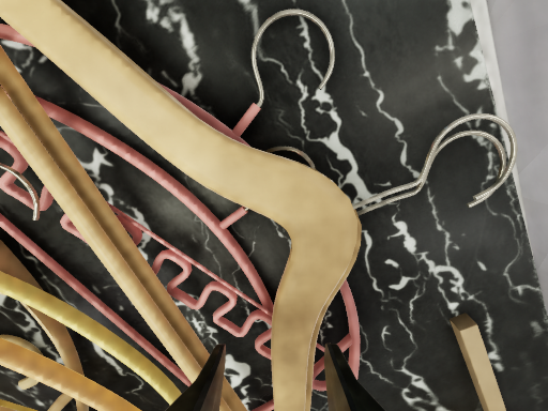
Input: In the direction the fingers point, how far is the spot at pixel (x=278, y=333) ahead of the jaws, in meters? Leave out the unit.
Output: 0.029
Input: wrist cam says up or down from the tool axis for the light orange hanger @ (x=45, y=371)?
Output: down
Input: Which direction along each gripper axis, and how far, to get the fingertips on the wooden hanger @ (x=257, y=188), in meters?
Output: 0.008 left / 0.096 up / 0.005 forward
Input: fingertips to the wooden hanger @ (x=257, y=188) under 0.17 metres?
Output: Yes.
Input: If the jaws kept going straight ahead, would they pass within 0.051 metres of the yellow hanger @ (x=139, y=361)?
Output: No.
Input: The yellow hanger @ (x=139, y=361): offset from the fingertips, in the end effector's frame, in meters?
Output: 0.097 left / 0.030 down / 0.052 forward
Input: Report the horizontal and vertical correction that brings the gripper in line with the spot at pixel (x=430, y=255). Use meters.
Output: 0.120 right / 0.045 up
